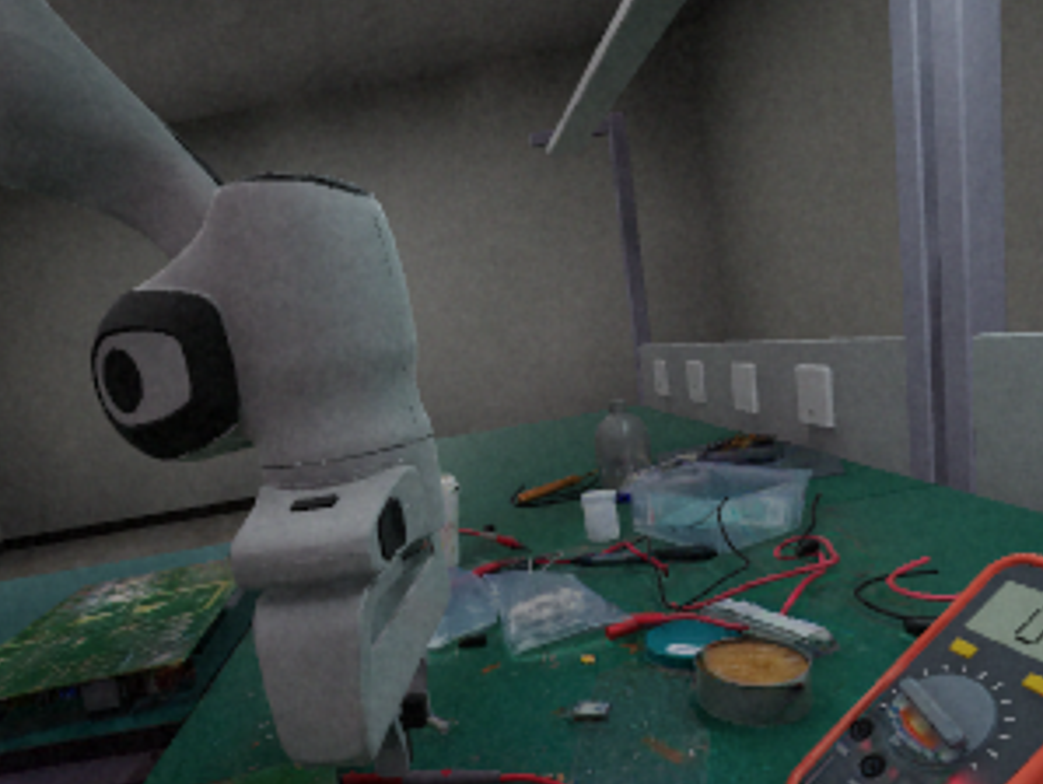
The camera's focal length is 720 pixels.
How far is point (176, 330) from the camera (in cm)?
32.6
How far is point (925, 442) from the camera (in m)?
0.798
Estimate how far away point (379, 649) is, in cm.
31.7
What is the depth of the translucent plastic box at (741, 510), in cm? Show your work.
True span ≈ 16.8 cm
Edges: (634, 501), (800, 515)
Span in pixels = √((800 − 634)² + (515 − 501)²) = 167 px
Distance = focal length × true span ÷ span in pixels = 720 × 16.8 ÷ 167 = 72.4 cm
